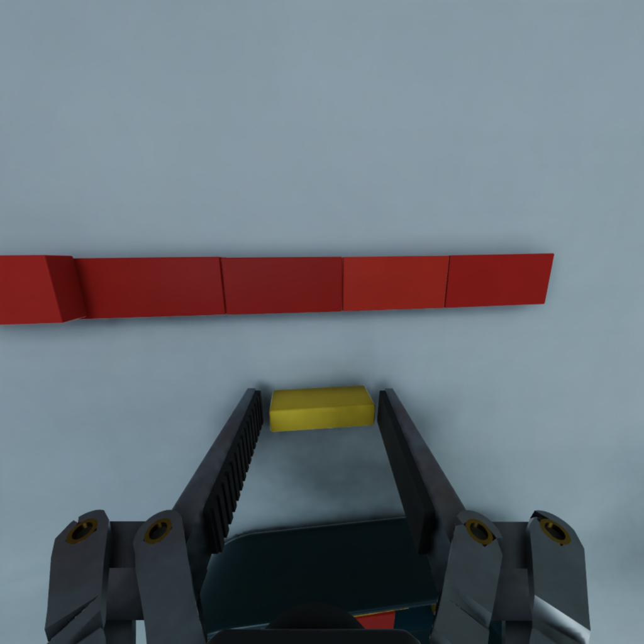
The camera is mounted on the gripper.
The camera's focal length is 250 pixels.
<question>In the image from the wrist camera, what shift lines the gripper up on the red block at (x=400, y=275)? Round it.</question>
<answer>right 4 centimeters / up 7 centimeters</answer>
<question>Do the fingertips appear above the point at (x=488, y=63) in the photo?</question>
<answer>no</answer>
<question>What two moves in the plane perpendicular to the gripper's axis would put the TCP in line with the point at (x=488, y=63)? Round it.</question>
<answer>right 8 centimeters / up 17 centimeters</answer>
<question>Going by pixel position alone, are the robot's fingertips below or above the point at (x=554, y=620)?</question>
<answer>above</answer>
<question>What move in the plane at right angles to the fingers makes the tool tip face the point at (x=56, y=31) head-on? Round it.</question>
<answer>left 11 centimeters / up 17 centimeters</answer>
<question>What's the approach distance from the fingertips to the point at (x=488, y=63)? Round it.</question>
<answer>3 centimeters</answer>
